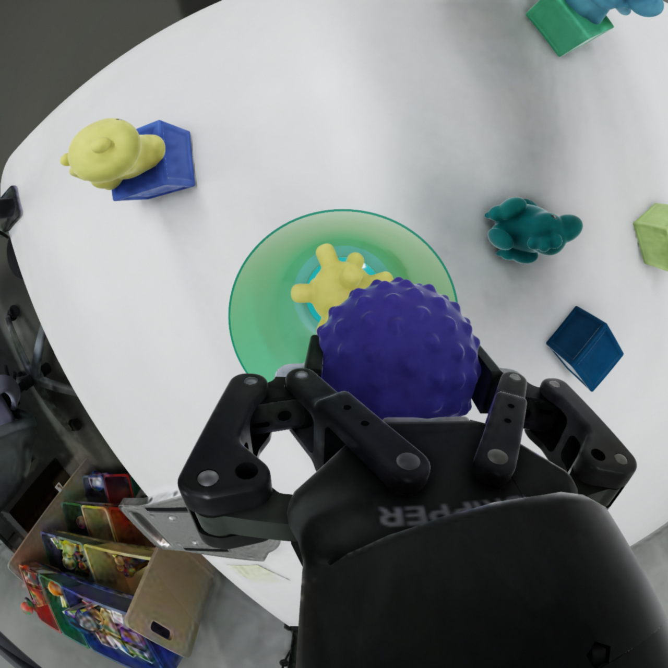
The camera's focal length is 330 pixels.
<question>From where the camera stands, is the teal toy animal at x=547, y=229 or the sticky note at x=255, y=574 closer? Reply in plain English.</question>
<answer>The teal toy animal, it seems.</answer>
<question>Depth-wise, how much farther is the chair at x=20, y=443 than the surface at x=151, y=316? No need to be exact. Reply in plain English.</question>
<answer>Around 38 cm deeper.</answer>
<question>The yellow toy at x=102, y=152 or the dark blue block at x=589, y=337: which one is farther away from the camera? Reply in plain English.</question>
<answer>Farther: the dark blue block</answer>
<question>Is the green block at x=557, y=39 further back in the scene than the surface at x=1, y=324?</question>
<answer>nope</answer>
<question>What's the distance to the surface at x=521, y=154 from the camera position? No need to be exact. Reply in plain English.</question>
<answer>Around 23 cm.</answer>
